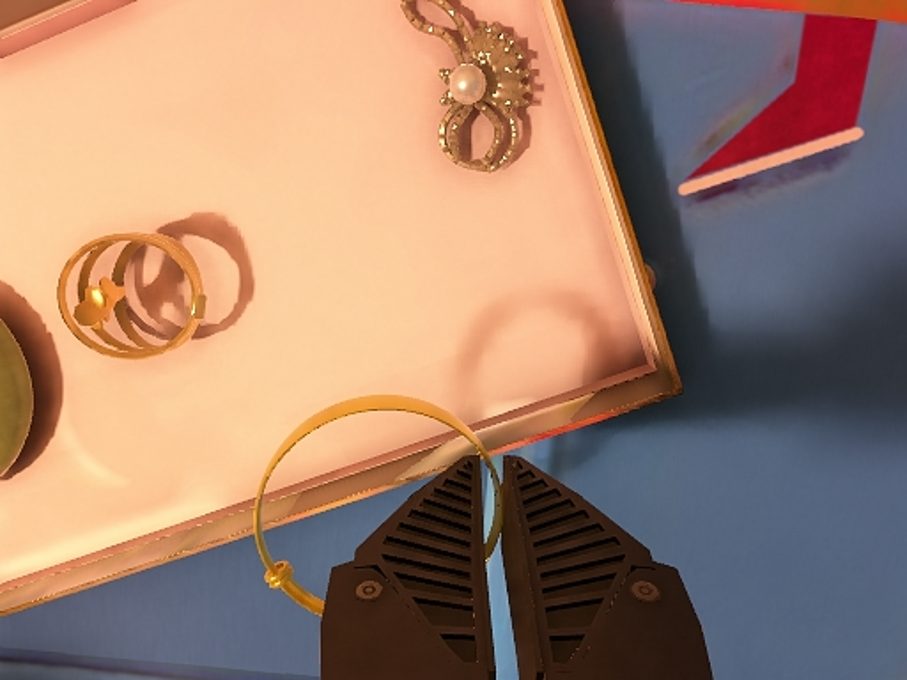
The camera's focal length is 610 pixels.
<question>find the forward offset of the gold ring from the fingertips along the tool axis
[A] 18 mm
[B] 30 mm
[C] 50 mm</question>
<answer>C</answer>
<question>find the forward offset of the rhinestone pearl brooch from the fingertips along the tool axis
[A] 14 mm
[B] 123 mm
[C] 29 mm
[D] 59 mm</question>
<answer>D</answer>
<question>Where does the gold ring sit laterally compared with the fingertips?
[A] right 117 mm
[B] left 117 mm</question>
<answer>B</answer>
<question>how much up/down does the arm need to go, in the gripper's frame, to face the gold ring straight on
[A] down 44 mm
[B] up 44 mm</question>
<answer>B</answer>
<question>What lateral and vertical jog brings the TCP onto the line toward the rhinestone pearl brooch?
[A] left 7 mm and down 102 mm
[B] left 7 mm and up 102 mm</question>
<answer>B</answer>
